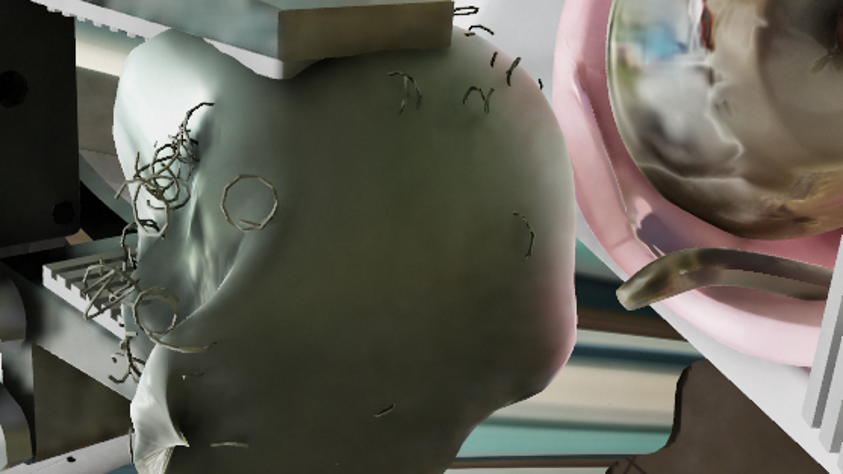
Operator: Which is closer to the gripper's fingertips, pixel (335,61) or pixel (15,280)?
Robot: pixel (335,61)
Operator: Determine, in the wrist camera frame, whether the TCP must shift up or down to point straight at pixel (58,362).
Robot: down
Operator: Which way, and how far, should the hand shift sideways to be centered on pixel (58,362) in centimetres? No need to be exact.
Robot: left 4
